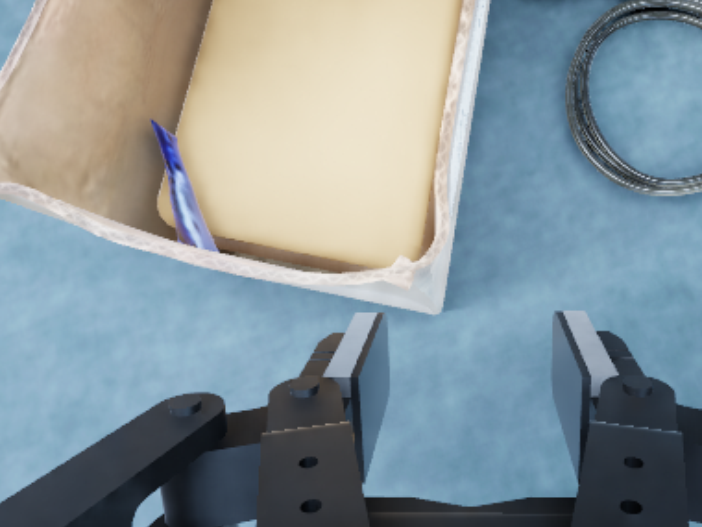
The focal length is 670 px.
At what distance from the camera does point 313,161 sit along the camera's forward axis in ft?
0.99

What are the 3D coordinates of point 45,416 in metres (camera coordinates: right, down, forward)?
(-0.159, 0.081, 0.379)

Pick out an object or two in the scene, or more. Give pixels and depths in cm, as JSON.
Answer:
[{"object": "cardboard box", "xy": [98, 32], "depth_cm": 25.8}]

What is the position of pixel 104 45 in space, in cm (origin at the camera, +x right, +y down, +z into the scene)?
(-9.1, -8.2, 26.3)

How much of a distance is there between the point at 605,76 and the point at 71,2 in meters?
0.26

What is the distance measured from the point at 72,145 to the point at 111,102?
0.02 m

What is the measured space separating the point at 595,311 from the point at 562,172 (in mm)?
76

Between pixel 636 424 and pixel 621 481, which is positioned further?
pixel 636 424

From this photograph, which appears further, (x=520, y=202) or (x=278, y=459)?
(x=520, y=202)

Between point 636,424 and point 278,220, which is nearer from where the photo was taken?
point 636,424

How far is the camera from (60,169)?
262 mm

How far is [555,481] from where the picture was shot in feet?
1.06

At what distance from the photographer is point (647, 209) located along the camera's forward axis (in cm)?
33.3

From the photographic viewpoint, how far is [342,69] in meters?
0.31

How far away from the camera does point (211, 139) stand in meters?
0.31

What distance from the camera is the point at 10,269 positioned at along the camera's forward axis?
15.62 inches

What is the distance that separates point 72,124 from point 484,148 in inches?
7.80

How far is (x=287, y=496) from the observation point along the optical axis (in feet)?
0.26
